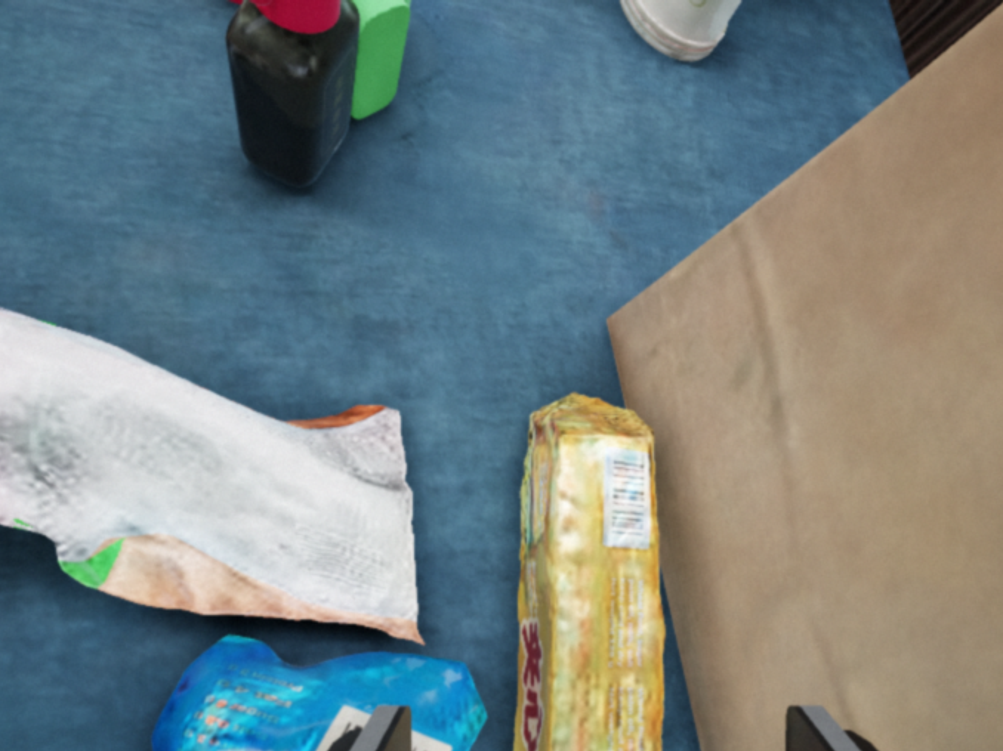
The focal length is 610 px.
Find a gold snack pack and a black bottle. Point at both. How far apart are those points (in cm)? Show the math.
Gold snack pack: at (591, 580), depth ~ 22.9 cm
Black bottle: at (280, 132), depth ~ 23.8 cm
Offset in the image plane ~ 21.0 cm
Depth offset = 23.8 - 22.9 = 0.9 cm
Straight-line distance = sqrt(offset in the image plane**2 + depth offset**2) = sqrt(21.0**2 + 0.9**2) = 21.0 cm
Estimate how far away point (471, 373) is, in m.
0.283
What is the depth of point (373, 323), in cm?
27.1
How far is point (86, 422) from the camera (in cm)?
17.9
